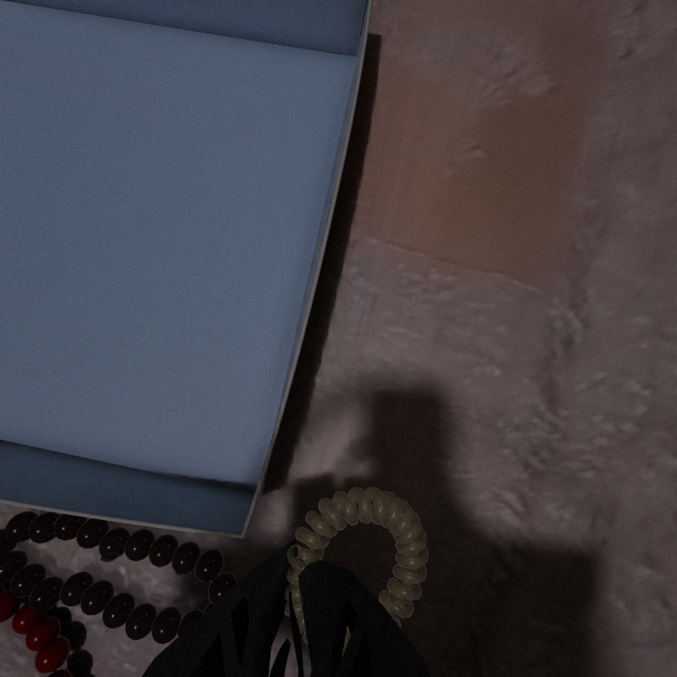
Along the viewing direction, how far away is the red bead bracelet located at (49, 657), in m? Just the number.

0.119

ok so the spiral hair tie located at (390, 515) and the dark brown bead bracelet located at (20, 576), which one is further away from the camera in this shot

dark brown bead bracelet

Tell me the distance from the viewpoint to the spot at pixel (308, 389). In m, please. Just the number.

0.145

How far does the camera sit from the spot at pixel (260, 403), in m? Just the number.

0.141

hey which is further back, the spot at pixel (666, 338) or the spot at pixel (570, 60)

spot at pixel (570, 60)

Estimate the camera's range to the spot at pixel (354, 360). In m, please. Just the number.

0.145

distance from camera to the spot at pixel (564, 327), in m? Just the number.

0.145

